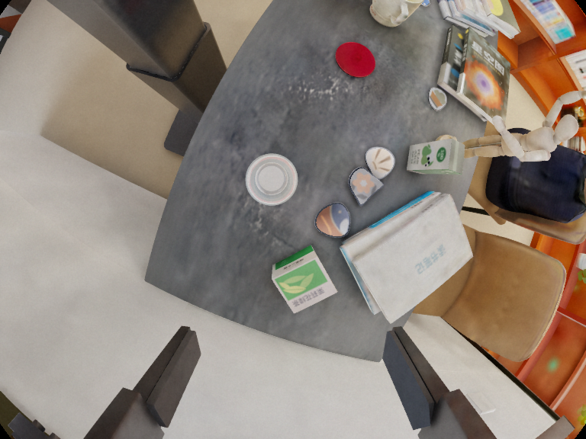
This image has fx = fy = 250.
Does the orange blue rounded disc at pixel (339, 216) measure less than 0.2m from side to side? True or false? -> True
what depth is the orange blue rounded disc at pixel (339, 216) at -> 0.457m
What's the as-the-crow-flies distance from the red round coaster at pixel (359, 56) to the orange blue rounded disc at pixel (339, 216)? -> 0.335m
